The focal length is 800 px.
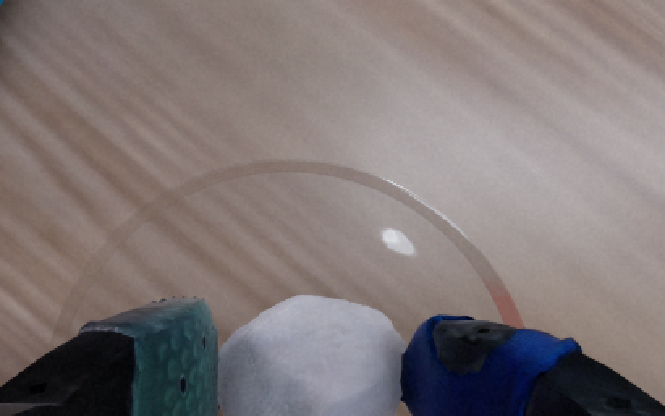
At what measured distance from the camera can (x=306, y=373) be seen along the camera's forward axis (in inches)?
4.34

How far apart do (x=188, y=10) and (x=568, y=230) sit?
3.72 inches

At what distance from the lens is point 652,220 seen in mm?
174

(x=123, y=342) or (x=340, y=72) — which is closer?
(x=123, y=342)

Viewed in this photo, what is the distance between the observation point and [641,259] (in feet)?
0.568

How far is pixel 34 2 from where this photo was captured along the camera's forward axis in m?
0.169

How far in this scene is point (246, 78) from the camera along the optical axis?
171 millimetres

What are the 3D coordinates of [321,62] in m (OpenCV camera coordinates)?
(-0.003, -0.032, 0.173)

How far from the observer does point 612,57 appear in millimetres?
178

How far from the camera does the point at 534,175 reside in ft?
0.569

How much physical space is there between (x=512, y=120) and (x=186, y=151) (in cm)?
7.0

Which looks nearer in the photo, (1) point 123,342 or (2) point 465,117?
(1) point 123,342

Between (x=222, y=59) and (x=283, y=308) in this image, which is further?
(x=222, y=59)

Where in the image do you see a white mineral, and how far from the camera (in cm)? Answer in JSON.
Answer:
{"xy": [335, 387], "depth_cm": 11.0}

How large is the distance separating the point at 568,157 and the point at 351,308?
0.075 meters

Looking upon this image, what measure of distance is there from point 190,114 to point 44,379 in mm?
94

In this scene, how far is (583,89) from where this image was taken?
0.580ft

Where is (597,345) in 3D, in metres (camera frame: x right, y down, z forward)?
(0.055, 0.029, 0.170)
